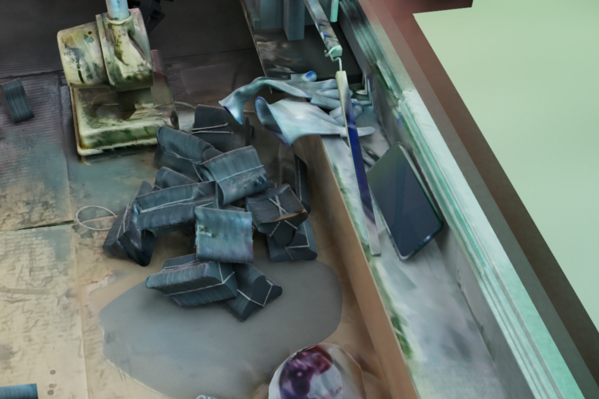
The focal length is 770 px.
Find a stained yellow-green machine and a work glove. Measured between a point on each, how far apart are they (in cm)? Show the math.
Stained yellow-green machine: at (103, 76), depth ≈ 123.6 cm
Work glove: at (289, 117), depth ≈ 113.4 cm
Difference in the image plane ≈ 31.7 cm
Depth difference = 123.6 - 113.4 = 10.2 cm
Total distance = √(difference in the image plane² + depth difference²) = √(31.7² + 10.2²) = 33.3 cm
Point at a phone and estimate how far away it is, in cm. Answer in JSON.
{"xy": [421, 214], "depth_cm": 98.9}
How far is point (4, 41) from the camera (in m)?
1.51
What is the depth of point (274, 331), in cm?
109.9
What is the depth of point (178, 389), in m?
1.03
